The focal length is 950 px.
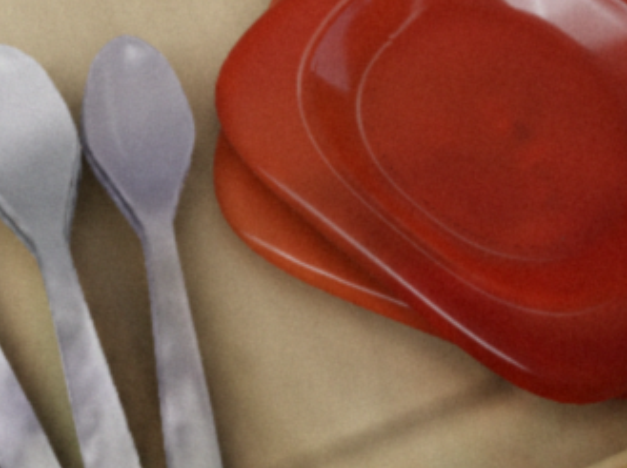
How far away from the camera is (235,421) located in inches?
9.93

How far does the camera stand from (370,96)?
0.303m

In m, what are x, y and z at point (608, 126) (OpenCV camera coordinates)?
(0.092, -0.034, 0.320)

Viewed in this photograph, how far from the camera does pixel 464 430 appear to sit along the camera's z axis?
0.880ft

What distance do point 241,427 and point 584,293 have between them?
103 mm

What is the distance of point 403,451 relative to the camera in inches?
10.27

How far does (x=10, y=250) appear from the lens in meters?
0.256

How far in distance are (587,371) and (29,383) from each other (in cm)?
14.7

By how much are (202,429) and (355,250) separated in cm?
6.6

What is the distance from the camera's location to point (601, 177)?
0.311m

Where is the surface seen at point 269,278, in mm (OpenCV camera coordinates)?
(-13, 13, 273)

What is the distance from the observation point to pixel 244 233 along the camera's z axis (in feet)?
0.882

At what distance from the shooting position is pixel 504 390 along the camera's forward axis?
0.277 m

